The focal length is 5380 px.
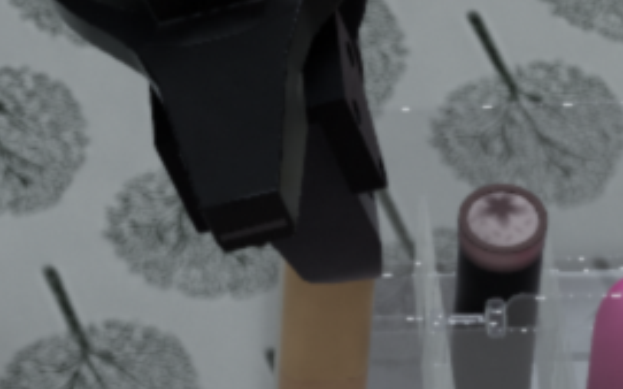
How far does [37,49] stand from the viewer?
140.8 centimetres

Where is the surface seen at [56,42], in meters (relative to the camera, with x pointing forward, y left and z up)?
(1.409, 0.067, 0.040)

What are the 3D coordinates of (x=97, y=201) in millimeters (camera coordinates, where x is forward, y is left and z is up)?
(1376, 55, -2)

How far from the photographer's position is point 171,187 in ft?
4.525

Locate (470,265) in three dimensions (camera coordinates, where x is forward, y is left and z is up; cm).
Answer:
(128.0, -3.8, -1.7)

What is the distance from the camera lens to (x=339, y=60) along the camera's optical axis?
3.453ft

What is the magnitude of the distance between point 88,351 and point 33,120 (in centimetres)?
7.6

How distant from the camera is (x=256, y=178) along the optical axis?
3.326 feet

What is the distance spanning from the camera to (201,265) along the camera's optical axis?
1363mm

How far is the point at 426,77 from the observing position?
140.5 cm

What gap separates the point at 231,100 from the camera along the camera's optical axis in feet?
3.359

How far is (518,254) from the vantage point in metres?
1.271

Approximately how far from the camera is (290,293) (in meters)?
1.146
